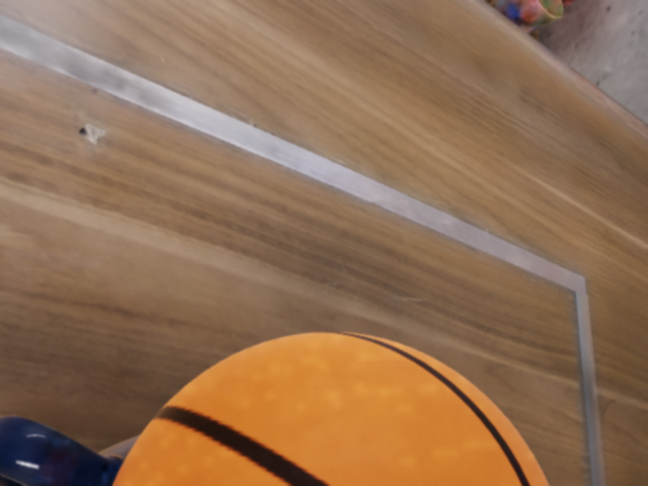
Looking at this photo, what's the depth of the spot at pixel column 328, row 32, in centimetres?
45.0 centimetres
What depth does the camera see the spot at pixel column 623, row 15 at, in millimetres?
909 millimetres
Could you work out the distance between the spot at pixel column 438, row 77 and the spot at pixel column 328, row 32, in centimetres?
11.3 centimetres
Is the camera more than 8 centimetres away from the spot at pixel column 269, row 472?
yes
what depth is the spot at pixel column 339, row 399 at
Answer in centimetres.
12.9 centimetres
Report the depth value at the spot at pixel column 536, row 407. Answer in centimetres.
46.6 centimetres
